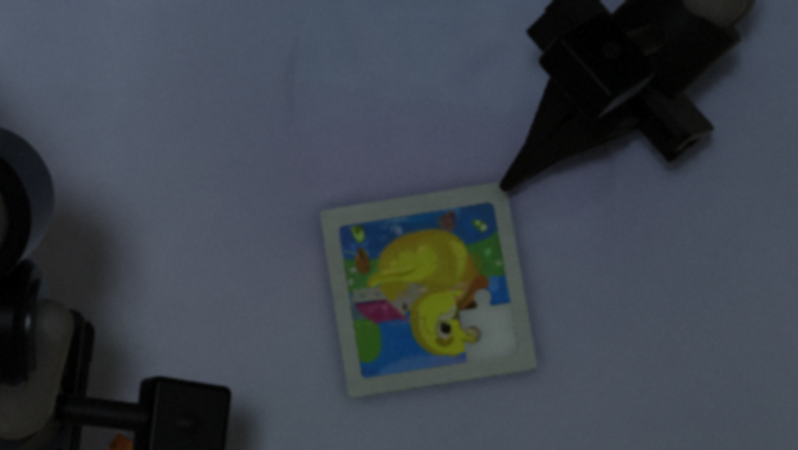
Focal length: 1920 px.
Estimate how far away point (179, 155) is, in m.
1.11
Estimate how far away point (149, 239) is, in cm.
111.0
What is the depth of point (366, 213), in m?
1.10
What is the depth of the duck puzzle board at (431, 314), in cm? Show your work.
True span ≈ 10.9 cm
Endpoints: (413, 195), (443, 384)
Span in the image = √((443 - 413)² + (384 - 195)²) = 191 px
Distance from the camera = focal length · true span / span in the image = 1920 · 10.9 / 191 = 109.6 cm
